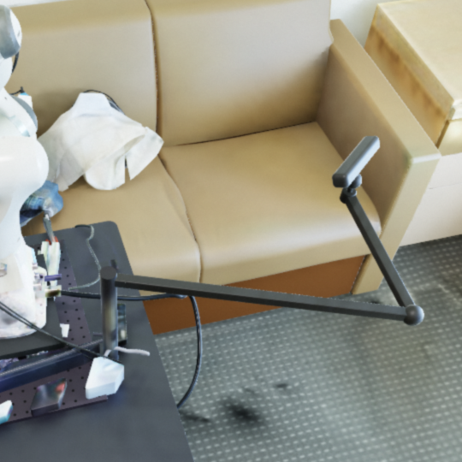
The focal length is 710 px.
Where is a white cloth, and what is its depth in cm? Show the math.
Location: (80, 136)
Edges: (59, 117), (124, 179)
Size in pixels = sqrt((124 - 59)**2 + (179 - 117)**2) = 90 px
True size ~ 26.8 cm
Distance = focal length * true size / size in pixels = 710 * 26.8 / 90 = 211.4 cm
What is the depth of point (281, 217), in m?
2.182
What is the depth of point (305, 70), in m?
2.331
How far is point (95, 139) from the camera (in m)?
2.076
